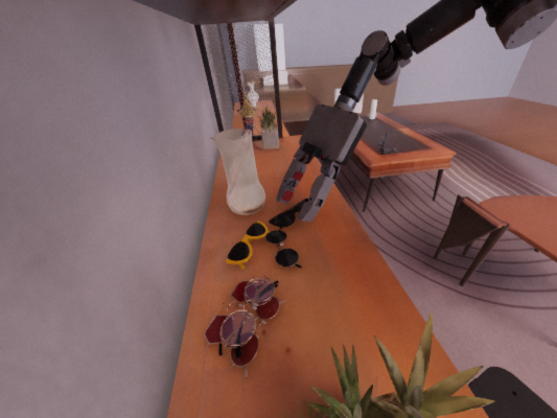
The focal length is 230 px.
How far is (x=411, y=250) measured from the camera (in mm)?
1515

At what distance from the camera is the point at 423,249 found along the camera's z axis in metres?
1.511

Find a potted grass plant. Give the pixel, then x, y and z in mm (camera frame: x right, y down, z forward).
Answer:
[270, 140], at (-32, -297, 1016)

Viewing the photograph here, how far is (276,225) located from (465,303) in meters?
1.269

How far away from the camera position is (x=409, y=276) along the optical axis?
1352 millimetres

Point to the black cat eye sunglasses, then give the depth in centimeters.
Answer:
(288,215), 60.2 centimeters

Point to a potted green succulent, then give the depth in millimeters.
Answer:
(426, 407), 191 millimeters

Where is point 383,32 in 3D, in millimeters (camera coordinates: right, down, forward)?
(227, -382, 485)

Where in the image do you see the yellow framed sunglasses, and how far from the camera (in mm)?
(238, 255), 502 mm

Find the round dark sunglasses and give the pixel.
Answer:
(281, 259)

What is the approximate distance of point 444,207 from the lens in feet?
6.086

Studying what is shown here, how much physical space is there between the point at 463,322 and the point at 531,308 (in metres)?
0.397

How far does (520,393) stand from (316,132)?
1.042 meters

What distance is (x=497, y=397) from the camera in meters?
0.678

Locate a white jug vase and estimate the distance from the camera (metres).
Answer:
(239, 169), 0.569 metres

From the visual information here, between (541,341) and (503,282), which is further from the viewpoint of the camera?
(503,282)

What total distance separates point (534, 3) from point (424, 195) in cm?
191.6

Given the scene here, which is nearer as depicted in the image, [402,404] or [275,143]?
[402,404]

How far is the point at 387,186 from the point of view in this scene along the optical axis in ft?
7.212

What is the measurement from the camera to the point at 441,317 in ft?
3.720

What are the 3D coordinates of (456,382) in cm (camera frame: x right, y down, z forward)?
(15.3, 14.9, 18.7)

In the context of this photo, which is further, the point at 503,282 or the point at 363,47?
the point at 503,282

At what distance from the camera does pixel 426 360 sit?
20.8 cm
